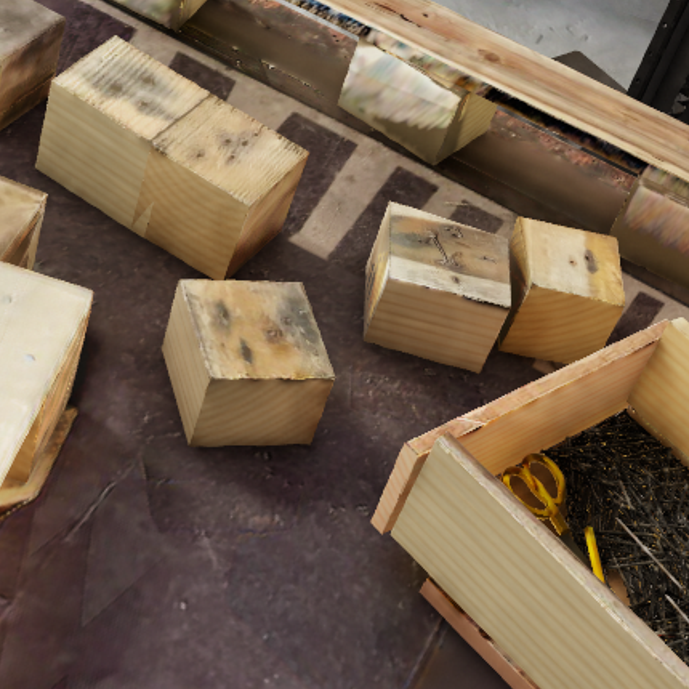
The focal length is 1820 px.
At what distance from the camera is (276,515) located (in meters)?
1.212

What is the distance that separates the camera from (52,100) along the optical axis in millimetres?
1357

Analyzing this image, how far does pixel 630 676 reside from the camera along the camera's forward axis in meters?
1.068

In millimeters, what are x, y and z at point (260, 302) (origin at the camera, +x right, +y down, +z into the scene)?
(-58, -29, 1259)

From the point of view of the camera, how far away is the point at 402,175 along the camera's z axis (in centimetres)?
151.8

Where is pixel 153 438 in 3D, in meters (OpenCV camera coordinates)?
(-0.130, 0.063, 1.231)

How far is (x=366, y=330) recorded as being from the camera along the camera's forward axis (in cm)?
135.6

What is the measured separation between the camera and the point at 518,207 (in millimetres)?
1535

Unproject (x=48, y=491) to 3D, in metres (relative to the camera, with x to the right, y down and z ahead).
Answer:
(-0.192, 0.095, 1.172)

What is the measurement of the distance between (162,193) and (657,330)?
1.212ft

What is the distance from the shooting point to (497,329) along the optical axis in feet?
4.393

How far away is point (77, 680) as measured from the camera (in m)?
1.071

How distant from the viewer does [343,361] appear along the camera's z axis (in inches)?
52.73
